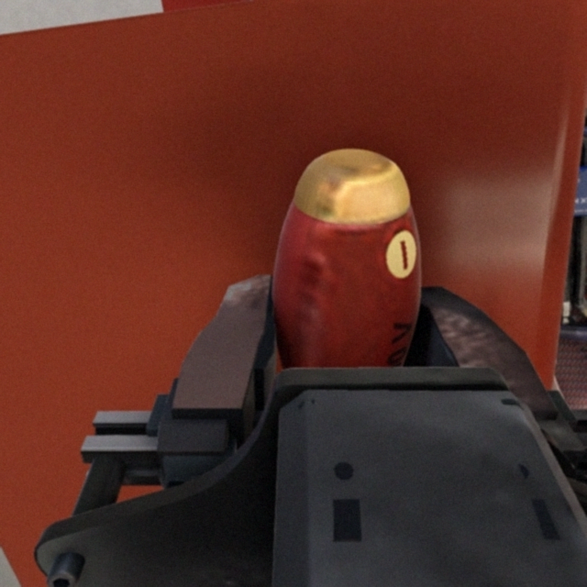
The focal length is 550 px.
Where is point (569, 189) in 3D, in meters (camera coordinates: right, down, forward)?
(0.070, -0.026, 0.140)

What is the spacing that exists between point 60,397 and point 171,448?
158 millimetres

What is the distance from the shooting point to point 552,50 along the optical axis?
4.95 inches

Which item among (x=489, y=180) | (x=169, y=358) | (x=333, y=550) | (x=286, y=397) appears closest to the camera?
(x=333, y=550)

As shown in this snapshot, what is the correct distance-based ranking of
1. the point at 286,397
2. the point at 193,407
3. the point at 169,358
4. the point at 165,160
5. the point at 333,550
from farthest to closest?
the point at 169,358 → the point at 165,160 → the point at 193,407 → the point at 286,397 → the point at 333,550

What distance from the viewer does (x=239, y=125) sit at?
0.153 metres

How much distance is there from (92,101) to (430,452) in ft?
0.483

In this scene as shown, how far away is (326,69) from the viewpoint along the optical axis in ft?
0.460

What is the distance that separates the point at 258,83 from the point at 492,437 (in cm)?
11.8

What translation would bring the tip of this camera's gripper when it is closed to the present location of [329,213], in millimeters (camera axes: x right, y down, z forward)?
(-5, -23, -36)

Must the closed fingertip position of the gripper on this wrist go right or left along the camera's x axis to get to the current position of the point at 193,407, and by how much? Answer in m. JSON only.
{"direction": "left", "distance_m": 0.028}

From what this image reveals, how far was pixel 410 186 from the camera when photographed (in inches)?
5.85

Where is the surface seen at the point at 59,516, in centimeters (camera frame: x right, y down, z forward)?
(-11.3, 10.8, 26.7)

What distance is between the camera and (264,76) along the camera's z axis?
145 mm

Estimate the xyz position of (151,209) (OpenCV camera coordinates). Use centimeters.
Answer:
(-4.4, -2.6, 17.3)

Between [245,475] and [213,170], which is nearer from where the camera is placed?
[245,475]

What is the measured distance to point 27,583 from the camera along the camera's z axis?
0.307m

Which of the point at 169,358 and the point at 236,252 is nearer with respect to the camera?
the point at 236,252

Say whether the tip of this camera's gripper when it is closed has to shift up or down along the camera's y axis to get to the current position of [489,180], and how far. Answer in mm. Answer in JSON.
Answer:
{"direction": "up", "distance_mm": 38}

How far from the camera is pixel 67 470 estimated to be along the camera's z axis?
0.813ft

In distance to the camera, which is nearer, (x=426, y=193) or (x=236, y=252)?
(x=426, y=193)

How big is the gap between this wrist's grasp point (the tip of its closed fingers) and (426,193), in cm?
4.4

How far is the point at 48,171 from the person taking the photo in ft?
0.579

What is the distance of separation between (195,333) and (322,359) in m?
0.087

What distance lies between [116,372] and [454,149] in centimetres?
14.6

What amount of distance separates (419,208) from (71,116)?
0.106m

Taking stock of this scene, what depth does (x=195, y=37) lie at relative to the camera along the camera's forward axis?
0.145m
